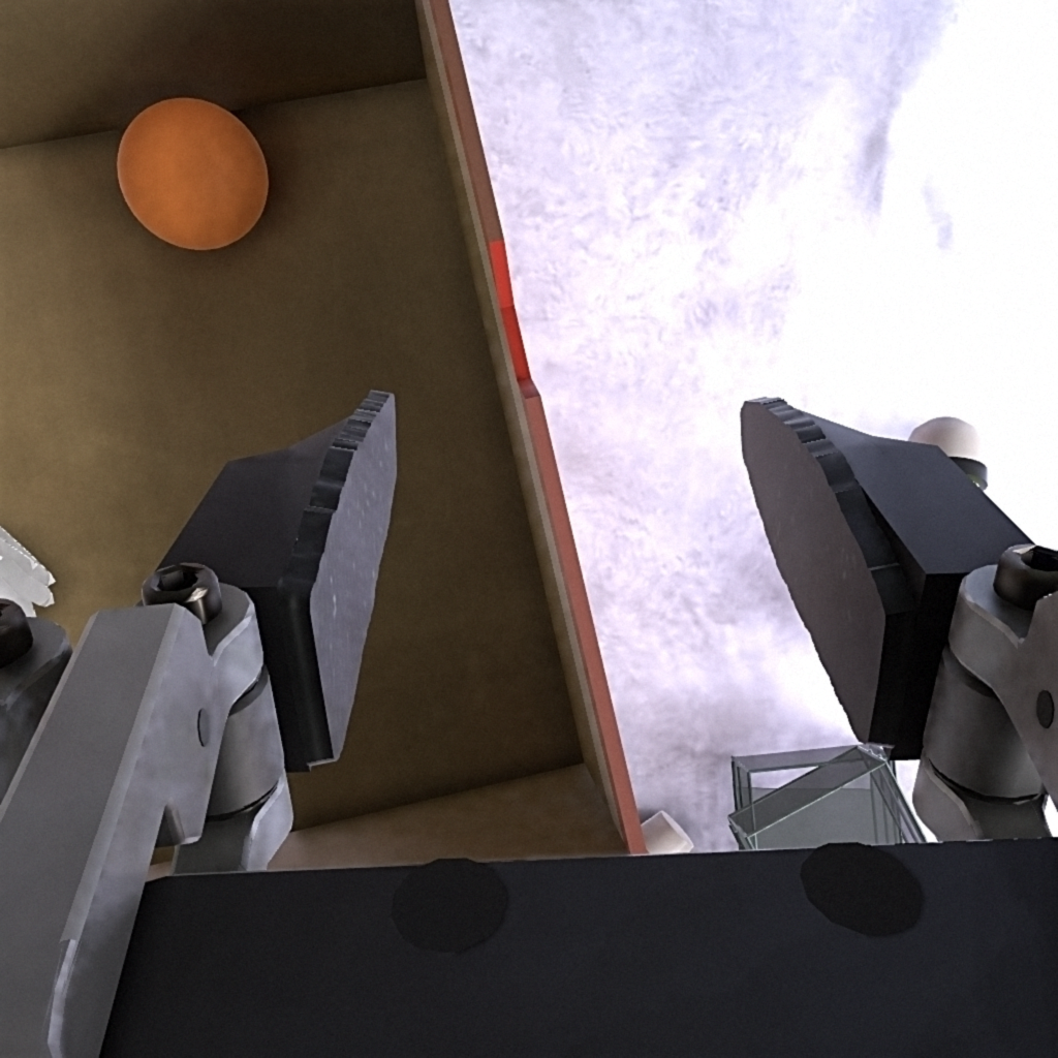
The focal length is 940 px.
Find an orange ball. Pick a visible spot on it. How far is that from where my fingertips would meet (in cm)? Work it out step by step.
Where the fingertips would meet: at (567, 419), depth ≈ 13.5 cm
Orange ball: at (180, 183), depth ≈ 24.8 cm
Ahead = object depth - fingertip depth = 24.8 - 13.5 = 11.3 cm
Right of the fingertips ≈ -9.7 cm
Down from the fingertips ≈ -7.5 cm
Straight-line distance = √(ahead² + right² + down²) = √(11.3² + (-9.7)² + (-7.5)²) = 16.7 cm
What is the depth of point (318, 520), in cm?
8.7
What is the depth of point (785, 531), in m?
0.110
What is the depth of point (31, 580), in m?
0.267
